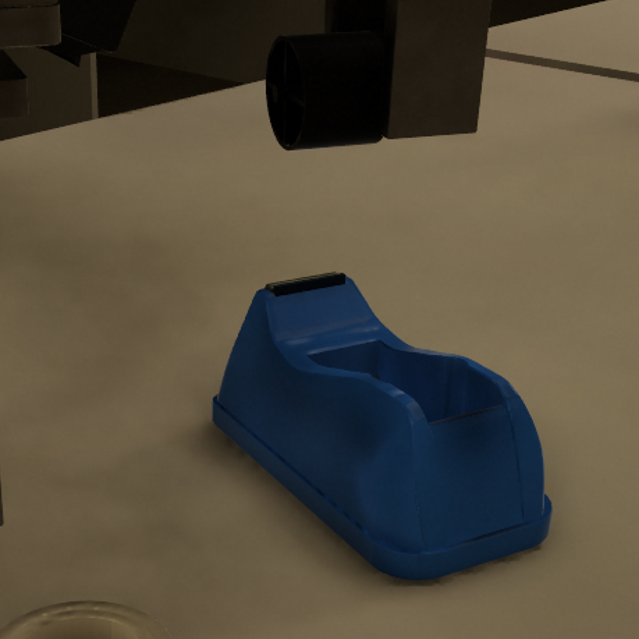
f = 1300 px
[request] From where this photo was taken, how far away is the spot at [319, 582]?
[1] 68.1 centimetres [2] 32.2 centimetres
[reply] 2
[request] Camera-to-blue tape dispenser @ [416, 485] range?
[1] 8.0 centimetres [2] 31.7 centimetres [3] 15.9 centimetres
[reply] 2
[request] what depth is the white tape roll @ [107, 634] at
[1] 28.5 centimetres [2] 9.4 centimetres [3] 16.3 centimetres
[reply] 1
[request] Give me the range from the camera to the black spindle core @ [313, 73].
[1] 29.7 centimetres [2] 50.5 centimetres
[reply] 1
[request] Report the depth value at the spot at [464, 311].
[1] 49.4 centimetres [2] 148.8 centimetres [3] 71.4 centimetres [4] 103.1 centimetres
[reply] 1
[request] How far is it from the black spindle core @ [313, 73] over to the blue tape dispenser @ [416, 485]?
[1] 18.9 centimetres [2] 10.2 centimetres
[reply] 2
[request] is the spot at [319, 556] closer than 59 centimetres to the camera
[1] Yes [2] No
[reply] 1
